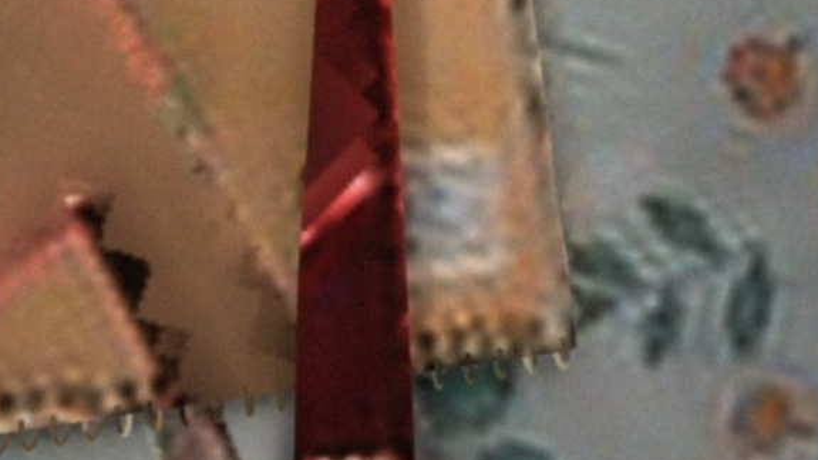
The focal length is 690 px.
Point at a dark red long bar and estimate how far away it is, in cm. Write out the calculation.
Location: (350, 234)
Edges: (297, 294), (408, 294)
Apparent size = 408 − 297 = 111 px
Physical size ≈ 2.9 cm
Depth = focal length × physical size / apparent size = 690 × 2.9 / 111 = 18.0 cm
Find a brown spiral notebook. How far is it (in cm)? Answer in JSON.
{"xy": [78, 175], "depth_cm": 19.9}
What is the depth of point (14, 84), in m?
0.20
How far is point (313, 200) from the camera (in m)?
0.18
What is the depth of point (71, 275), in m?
0.20
